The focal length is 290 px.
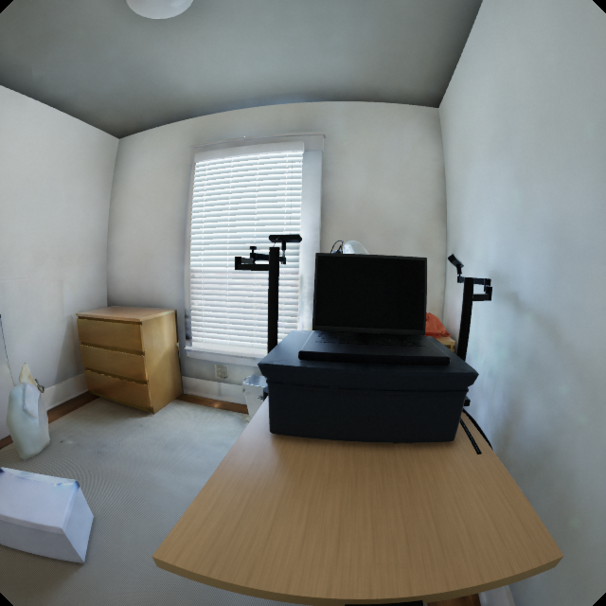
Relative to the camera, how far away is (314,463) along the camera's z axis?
520 millimetres

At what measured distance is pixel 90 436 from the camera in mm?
1450

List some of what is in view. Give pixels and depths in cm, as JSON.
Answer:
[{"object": "dark storage box", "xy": [423, 410], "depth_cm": 55.9}, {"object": "bag", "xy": [27, 418], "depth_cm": 107.6}, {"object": "white lidded box", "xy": [36, 492], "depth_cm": 62.5}, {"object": "wooden furniture", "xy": [111, 389], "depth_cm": 195.2}, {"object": "laptop", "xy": [360, 290], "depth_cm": 85.7}]

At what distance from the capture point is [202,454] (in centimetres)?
153.0

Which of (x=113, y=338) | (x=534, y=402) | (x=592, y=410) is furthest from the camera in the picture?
(x=113, y=338)

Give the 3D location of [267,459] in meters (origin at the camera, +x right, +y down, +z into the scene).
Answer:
(-0.072, 0.320, 0.527)

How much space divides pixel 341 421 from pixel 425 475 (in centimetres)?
21.8

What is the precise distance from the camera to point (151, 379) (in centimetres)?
191.5

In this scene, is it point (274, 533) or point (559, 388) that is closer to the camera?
point (274, 533)

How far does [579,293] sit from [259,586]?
3.076 feet

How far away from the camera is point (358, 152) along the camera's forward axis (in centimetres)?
191.0

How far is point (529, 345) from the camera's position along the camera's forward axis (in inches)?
30.86

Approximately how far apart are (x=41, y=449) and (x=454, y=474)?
7.061 feet

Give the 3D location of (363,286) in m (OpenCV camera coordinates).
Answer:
(0.181, -0.050, 0.856)

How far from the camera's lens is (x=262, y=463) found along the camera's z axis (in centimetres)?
51.3

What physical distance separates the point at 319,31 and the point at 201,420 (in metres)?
2.654

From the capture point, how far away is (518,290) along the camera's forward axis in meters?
0.890

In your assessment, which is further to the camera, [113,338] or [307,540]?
[113,338]
